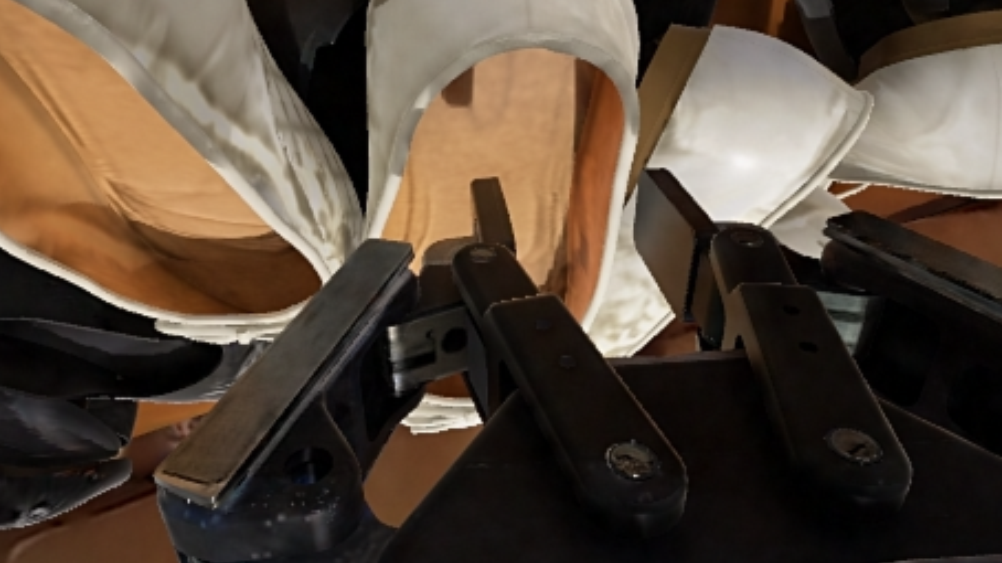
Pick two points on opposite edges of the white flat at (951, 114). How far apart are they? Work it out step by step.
True span ≈ 6.7 cm
Opposite edges: (951, 17), (951, 193)
Span in pixels = 193 - 17 = 176 px
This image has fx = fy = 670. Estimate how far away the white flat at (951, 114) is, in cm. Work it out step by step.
Distance = focal length · true span / span in pixels = 670 · 6.7 / 176 = 25.5 cm
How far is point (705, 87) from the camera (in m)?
0.214
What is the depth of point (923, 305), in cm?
11.0
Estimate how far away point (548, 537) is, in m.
0.074
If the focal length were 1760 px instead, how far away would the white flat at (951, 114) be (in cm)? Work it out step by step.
Distance = focal length · true span / span in pixels = 1760 · 6.7 / 176 = 67.0 cm
